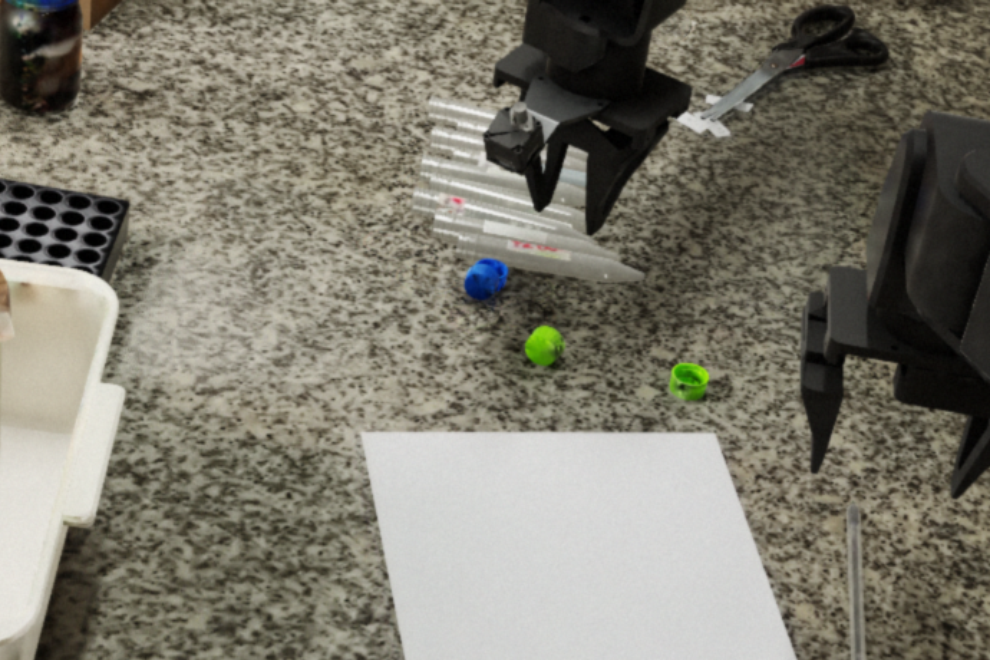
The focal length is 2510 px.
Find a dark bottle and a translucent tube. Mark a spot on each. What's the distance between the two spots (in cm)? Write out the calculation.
Dark bottle: pixel (43, 38), depth ≈ 159.8 cm
Translucent tube: pixel (472, 241), depth ≈ 156.0 cm
Offset across the image ≈ 30.3 cm
Depth offset = 159.8 - 156.0 = 3.8 cm
Straight-line distance = sqrt(offset across the image^2 + depth offset^2) = sqrt(30.3^2 + 3.8^2) = 30.5 cm
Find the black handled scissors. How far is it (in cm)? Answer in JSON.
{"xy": [832, 52], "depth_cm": 181.3}
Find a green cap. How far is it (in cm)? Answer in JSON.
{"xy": [547, 343], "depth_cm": 148.3}
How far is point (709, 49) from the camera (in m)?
1.816
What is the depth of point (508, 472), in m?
1.410
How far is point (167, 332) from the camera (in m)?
1.474
